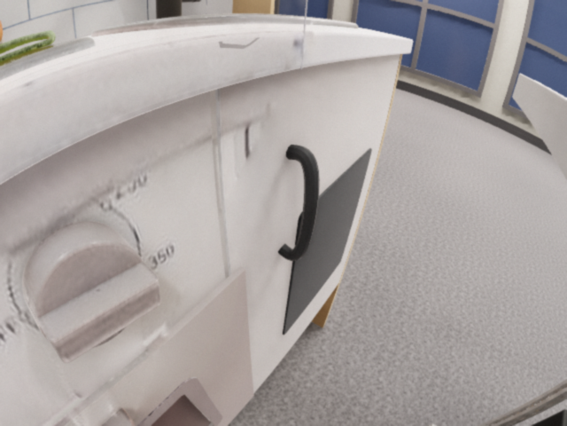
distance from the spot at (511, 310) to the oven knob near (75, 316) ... 108 cm.
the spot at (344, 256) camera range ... 47 cm.
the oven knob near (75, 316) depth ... 6 cm.
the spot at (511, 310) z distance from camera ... 71 cm.
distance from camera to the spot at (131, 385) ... 11 cm.
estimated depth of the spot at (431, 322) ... 69 cm.
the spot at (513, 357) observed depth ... 58 cm.
